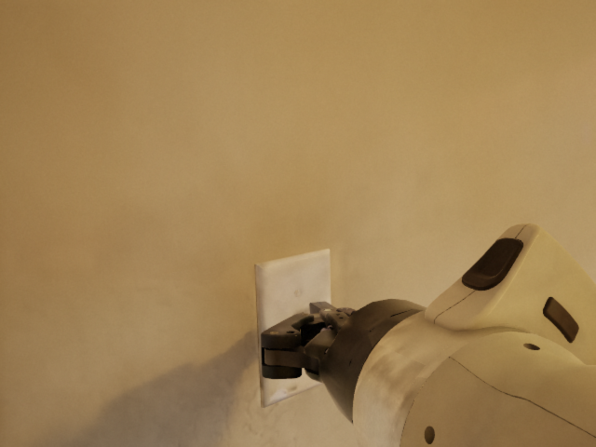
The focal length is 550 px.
Query: Tell me the distance between the camera and the spot at pixel (452, 391). Answer in inches. Answer in JSON.
Result: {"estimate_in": 7.5}
Query: What's the range from the camera to the spot at pixel (397, 263), in inches? Answer in JSON.
Result: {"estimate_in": 21.9}
Query: Looking at this photo, what's the depth of the spot at pixel (101, 253), in inches? Answer in JSON.
Result: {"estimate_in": 14.4}
Query: Find the distance between the spot at pixel (330, 134) and the camera. Answer in inches. Answer in JSON.
Result: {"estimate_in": 18.9}
Query: Which is the more distant of the spot at pixel (541, 108) and the spot at pixel (142, 196)? Answer in JSON.
Result: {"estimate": "spot at pixel (541, 108)"}
Query: How far into the scene is the spot at pixel (326, 20), counting from the camera, in inches? Answer in JSON.
Result: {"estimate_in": 18.2}
Query: Estimate, in the real 3D scene, the distance from the spot at pixel (541, 108) to the spot at pixel (397, 263). Answer in inches. Answer in JSON.
Result: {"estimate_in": 12.3}
